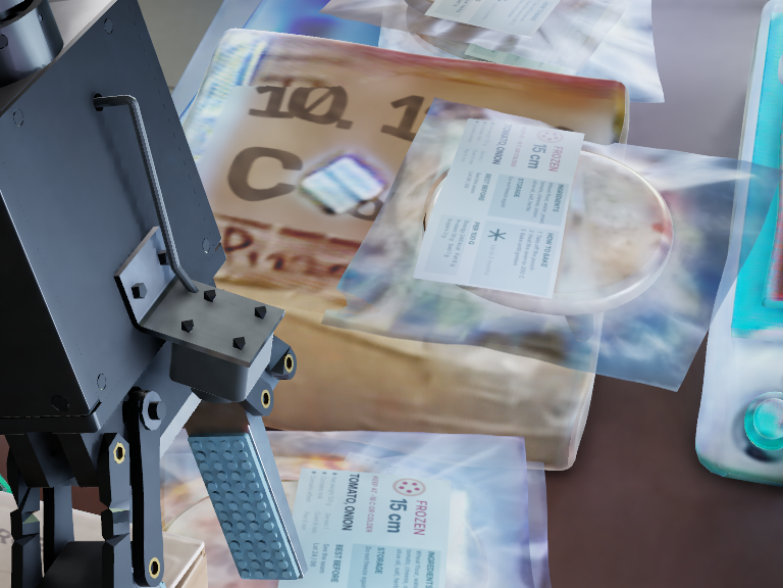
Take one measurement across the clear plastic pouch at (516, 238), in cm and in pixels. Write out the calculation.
True span ≈ 19.0 cm
Endpoints: (380, 211), (733, 283)
Apparent span = √((733 - 380)² + (283 - 211)²) = 360 px
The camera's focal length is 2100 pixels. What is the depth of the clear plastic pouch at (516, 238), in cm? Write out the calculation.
Depth = focal length · true span / apparent span = 2100 · 19.0 / 360 = 110.8 cm
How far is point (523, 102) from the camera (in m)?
1.207
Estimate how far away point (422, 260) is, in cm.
108.1
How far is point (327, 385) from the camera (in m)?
1.084
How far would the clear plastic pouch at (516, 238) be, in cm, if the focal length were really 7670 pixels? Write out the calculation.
Depth = focal length · true span / apparent span = 7670 · 19.0 / 360 = 404.8 cm
